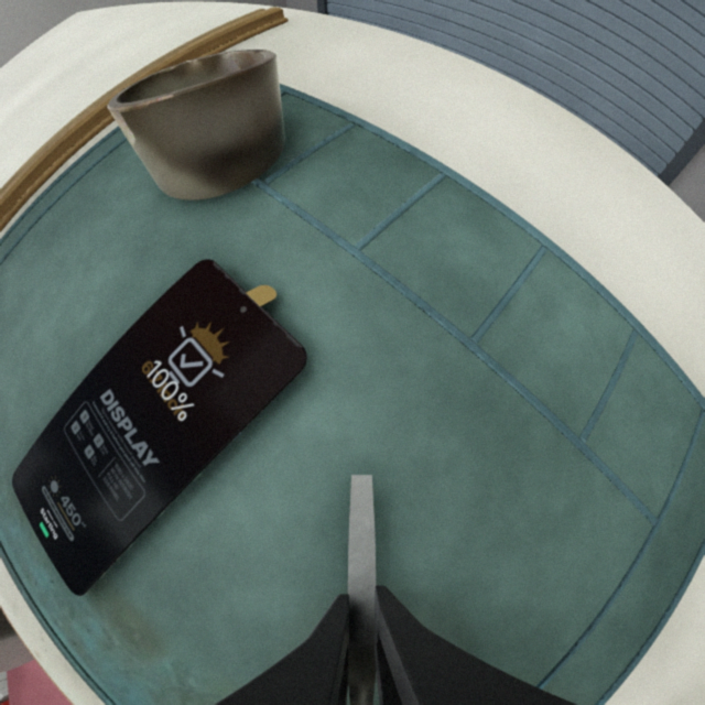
**Question:** In the gripper's own coordinates, how far up or down is the grey-beige tapered cylinder at 228,105 from its approach axis? (in mm) Answer in a sentence.
**Answer:** In the wrist camera image, the vertical offset of the grey-beige tapered cylinder at 228,105 from the gripper's pointing line is 184mm up.

**Question:** How far do the fingertips need to slide left or right to match up with the grey-beige tapered cylinder at 228,105? (in mm) Answer in a sentence.
**Answer:** To line the gripper up with the grey-beige tapered cylinder at 228,105, it needs to move 58mm left.

**Question:** So how far away from us is the grey-beige tapered cylinder at 228,105 in this picture? (in mm) Answer in a sentence.
**Answer:** From where the picture was taken, the grey-beige tapered cylinder at 228,105 is about 129mm away.

